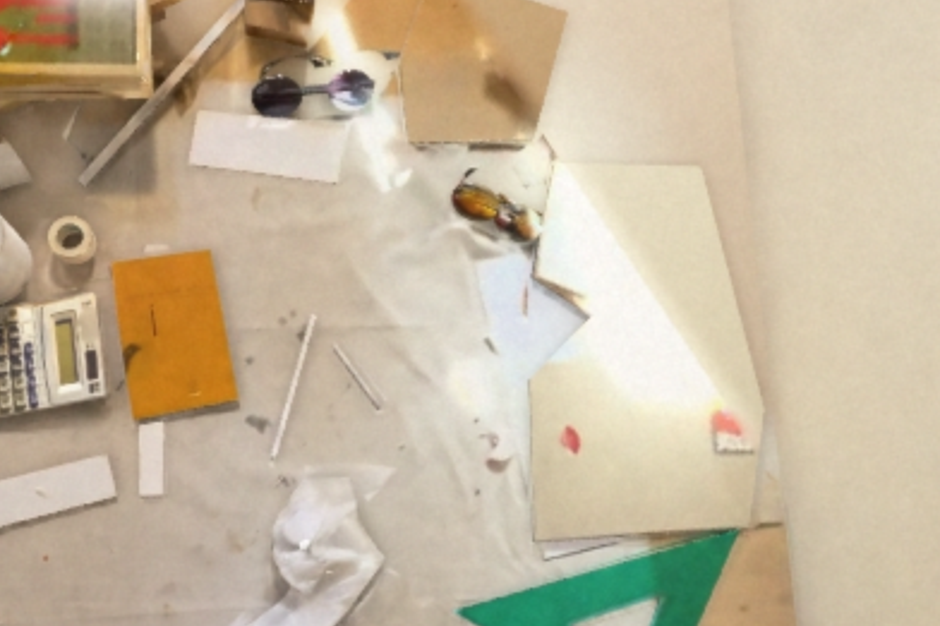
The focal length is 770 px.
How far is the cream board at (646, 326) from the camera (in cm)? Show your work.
Real size ≈ 41.8 cm
Endpoints: (646, 166), (646, 534)
Apparent size = 534 − 166 = 368 px
Depth = focal length × real size / apparent size = 770 × 41.8 / 368 = 87.5 cm
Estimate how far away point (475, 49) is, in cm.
89.8
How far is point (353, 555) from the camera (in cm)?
75.4
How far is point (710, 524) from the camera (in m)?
0.833
